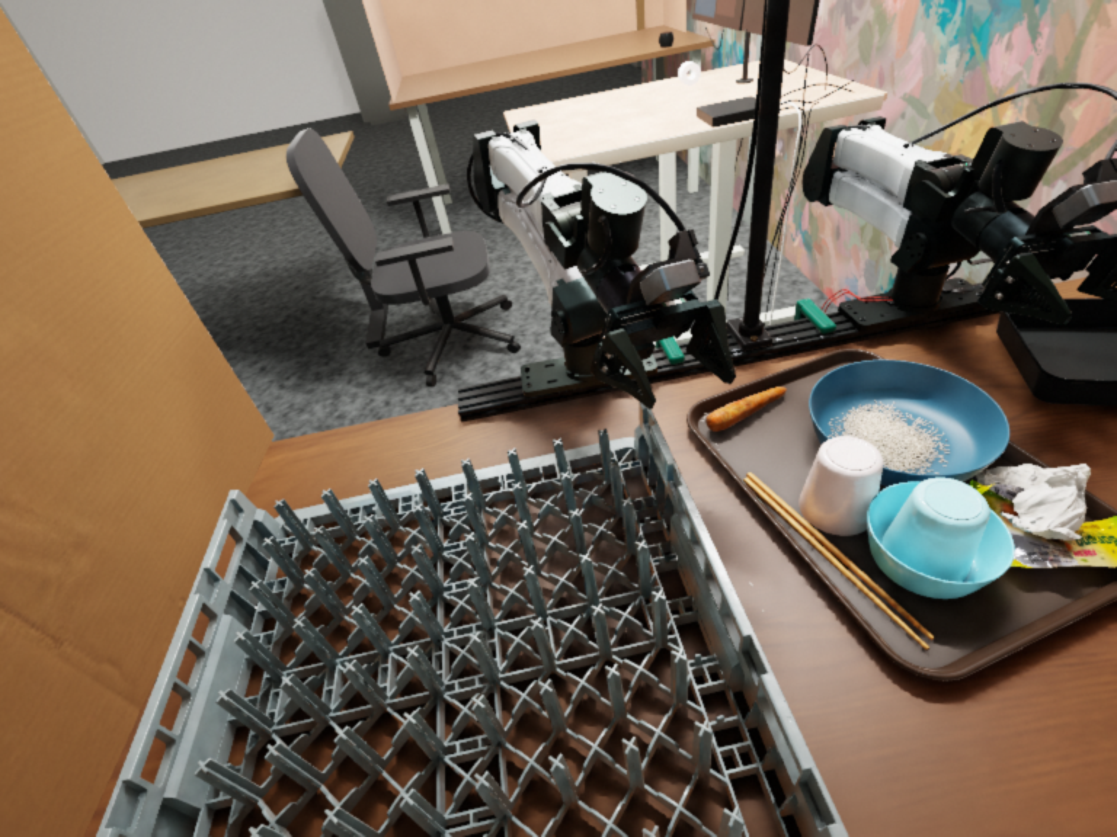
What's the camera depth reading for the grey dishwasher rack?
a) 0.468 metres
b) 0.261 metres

a

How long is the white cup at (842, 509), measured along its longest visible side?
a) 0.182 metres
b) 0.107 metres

b

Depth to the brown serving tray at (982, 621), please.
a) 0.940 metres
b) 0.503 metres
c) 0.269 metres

b

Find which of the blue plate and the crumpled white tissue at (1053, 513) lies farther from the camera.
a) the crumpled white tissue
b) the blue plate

b

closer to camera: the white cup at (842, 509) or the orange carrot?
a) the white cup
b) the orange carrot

a

